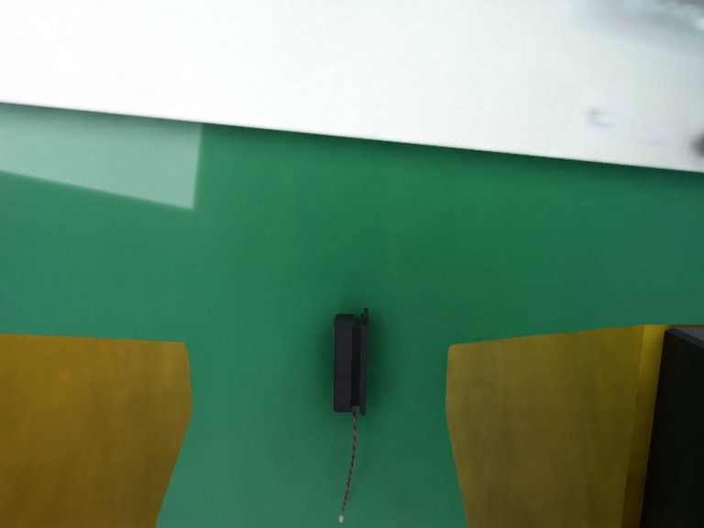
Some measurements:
The move that takes the tool tip to the spot at pixel (680, 6), in its own frame, is 80 mm right, 77 mm up and 31 mm forward.
The gripper is lined up with the spot at pixel (652, 139) once it moves 79 mm right and 48 mm up.
The black component @ (344, 357) lies roughly 38 mm from the fingertips.
